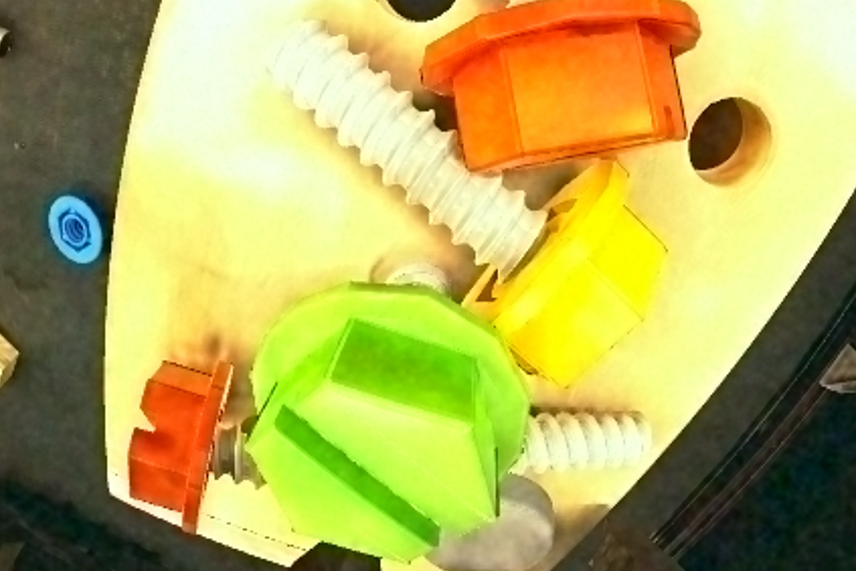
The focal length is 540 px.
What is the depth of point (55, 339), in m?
0.246
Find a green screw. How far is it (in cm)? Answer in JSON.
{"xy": [343, 410], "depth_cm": 4.7}
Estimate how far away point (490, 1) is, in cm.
7.3
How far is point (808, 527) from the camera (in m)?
0.241
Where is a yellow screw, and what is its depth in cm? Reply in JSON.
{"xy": [539, 272], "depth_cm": 5.8}
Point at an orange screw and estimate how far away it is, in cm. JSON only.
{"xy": [559, 35], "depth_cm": 5.0}
